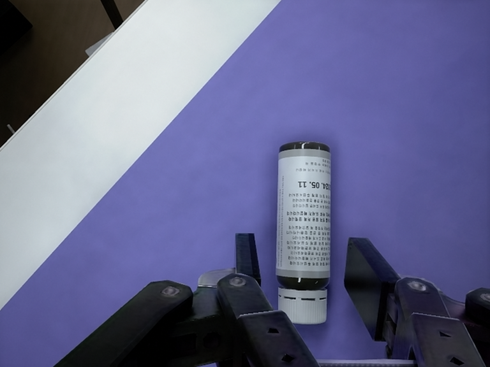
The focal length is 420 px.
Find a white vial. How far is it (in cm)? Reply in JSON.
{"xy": [295, 257], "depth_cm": 17.9}
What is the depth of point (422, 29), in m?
0.219
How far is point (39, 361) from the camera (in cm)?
19.3
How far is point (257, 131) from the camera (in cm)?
21.0
